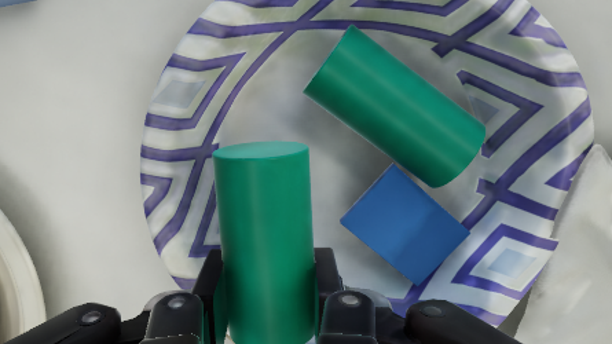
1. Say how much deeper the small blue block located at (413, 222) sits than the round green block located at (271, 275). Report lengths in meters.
0.042 m
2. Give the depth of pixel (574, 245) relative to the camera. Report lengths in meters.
0.164 m
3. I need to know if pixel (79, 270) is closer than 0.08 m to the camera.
nope
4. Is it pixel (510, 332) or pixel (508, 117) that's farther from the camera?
pixel (510, 332)
